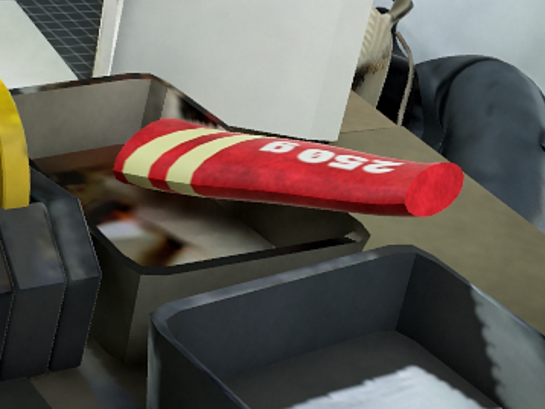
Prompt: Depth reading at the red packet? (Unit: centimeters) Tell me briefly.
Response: The distance from the camera to the red packet is 70.5 cm.

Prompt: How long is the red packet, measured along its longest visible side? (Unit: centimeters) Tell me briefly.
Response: From one end to the other, the red packet is roughly 15.4 cm.

